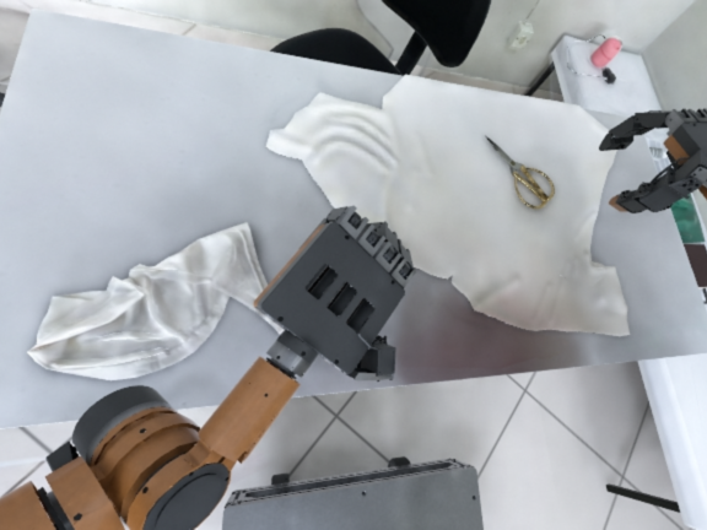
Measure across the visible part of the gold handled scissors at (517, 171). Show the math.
Physical size ~ 15.9 cm
Edge pixels: (492, 146), (547, 201)
Apparent size = sqrt((547 - 492)**2 + (201 - 146)**2) = 78 px
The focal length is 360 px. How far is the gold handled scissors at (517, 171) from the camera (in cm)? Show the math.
Depth = focal length * physical size / apparent size = 360 * 15.9 / 78 = 73.4 cm
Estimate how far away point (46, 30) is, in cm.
54.1
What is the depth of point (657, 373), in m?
1.138
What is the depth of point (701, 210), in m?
1.438
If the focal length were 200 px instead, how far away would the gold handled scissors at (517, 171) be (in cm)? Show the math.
Depth = focal length * physical size / apparent size = 200 * 15.9 / 78 = 40.8 cm
